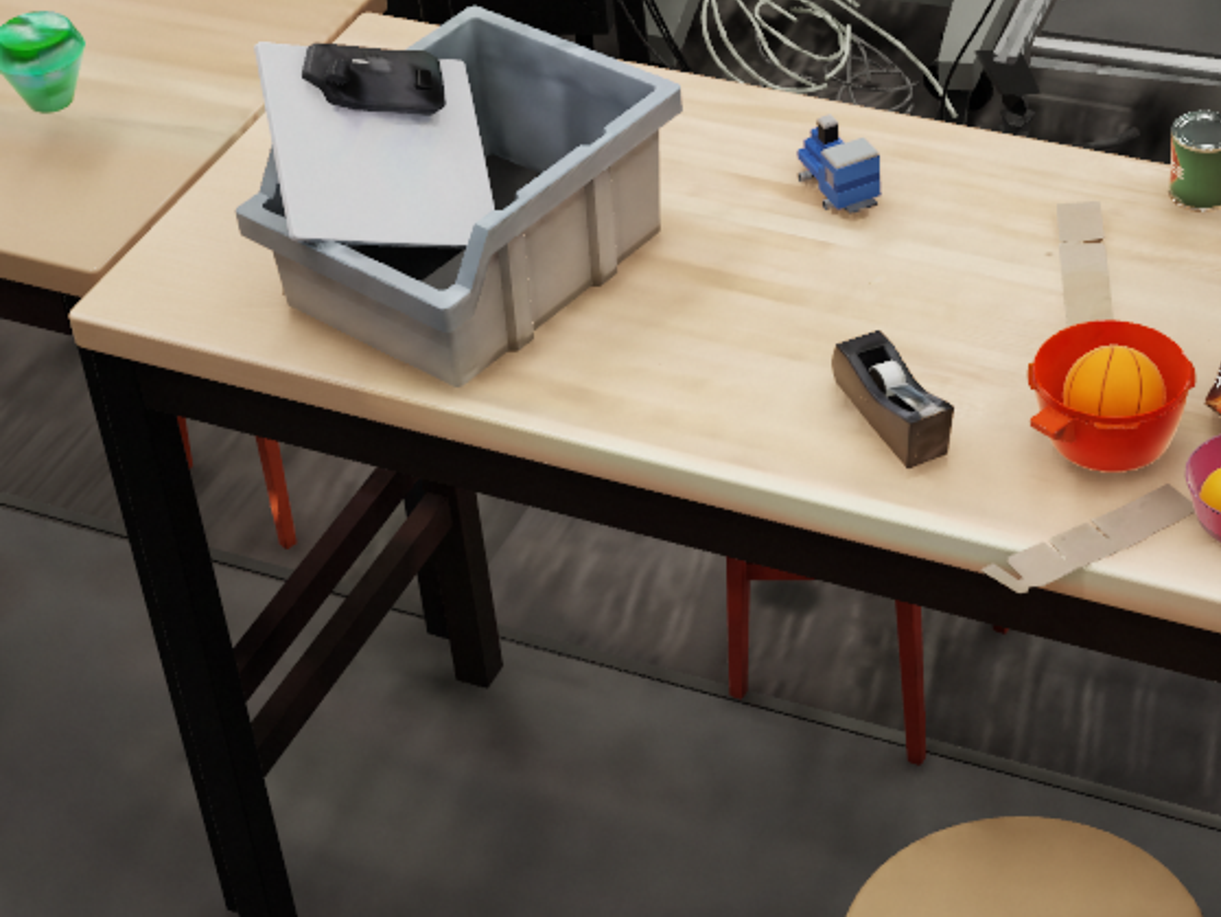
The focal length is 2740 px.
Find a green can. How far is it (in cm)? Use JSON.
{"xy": [1198, 171], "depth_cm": 267.0}
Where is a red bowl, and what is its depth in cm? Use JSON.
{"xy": [1051, 368], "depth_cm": 244.9}
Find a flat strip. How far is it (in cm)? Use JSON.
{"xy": [1090, 307], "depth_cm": 259.1}
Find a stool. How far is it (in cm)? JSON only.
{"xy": [906, 648], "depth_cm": 340.2}
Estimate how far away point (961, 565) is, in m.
2.381
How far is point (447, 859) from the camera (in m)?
3.451
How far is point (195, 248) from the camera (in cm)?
276.3
